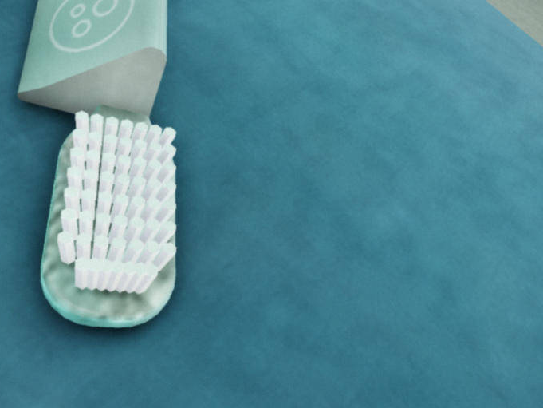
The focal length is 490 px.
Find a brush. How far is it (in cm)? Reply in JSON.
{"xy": [131, 186], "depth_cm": 13.2}
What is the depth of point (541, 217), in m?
0.21
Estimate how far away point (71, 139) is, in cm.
14.4
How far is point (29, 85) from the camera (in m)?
0.15
